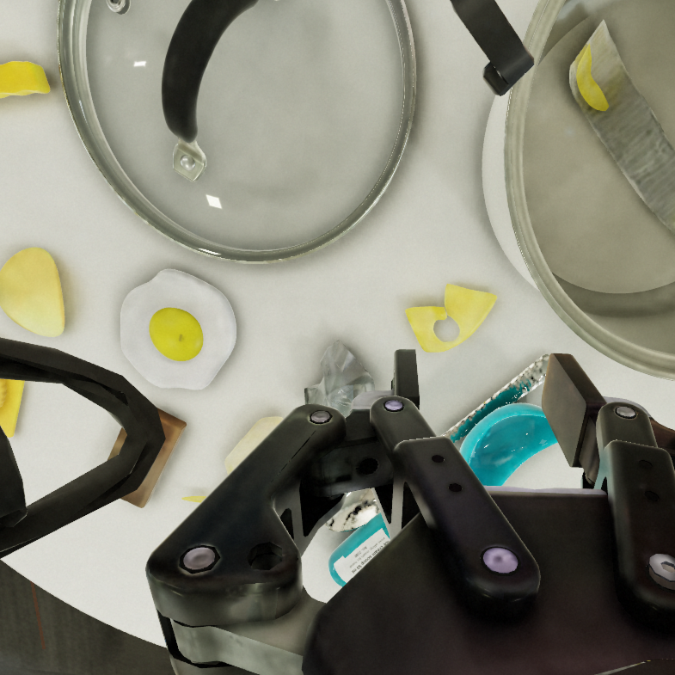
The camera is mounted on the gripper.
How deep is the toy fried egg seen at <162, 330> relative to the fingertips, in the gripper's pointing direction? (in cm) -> The axial distance from the jaws to the toy fried egg seen at <162, 330> is 10.2 centimetres.
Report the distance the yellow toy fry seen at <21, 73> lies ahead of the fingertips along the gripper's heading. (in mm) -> The along-axis distance from the fingertips to the yellow toy fry seen at <21, 73> works out to 119 millimetres.
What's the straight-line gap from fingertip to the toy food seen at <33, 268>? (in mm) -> The gap between the jaw tips and the toy food seen at <33, 268> is about 255 millimetres.
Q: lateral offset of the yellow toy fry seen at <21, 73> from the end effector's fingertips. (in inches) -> In the left-right direction, the yellow toy fry seen at <21, 73> is displaced from the claw by 8.2 inches left.
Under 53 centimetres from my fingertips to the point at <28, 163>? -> yes
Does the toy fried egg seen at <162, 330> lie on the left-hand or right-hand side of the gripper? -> From the hand's current position, the toy fried egg seen at <162, 330> is to the left.
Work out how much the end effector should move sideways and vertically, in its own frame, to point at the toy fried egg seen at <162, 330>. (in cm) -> Aligning the claw with the toy fried egg seen at <162, 330> in the gripper's own frame takes 16.1 centimetres left and 2.5 centimetres down.
